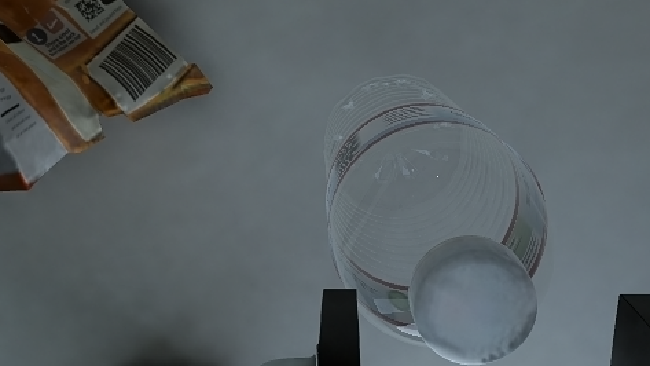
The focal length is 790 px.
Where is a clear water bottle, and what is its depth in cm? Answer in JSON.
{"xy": [437, 168], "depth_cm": 20.0}
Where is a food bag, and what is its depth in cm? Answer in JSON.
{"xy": [36, 63], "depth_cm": 30.3}
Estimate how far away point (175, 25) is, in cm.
35.2
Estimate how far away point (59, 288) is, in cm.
38.8
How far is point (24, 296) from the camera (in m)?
0.390
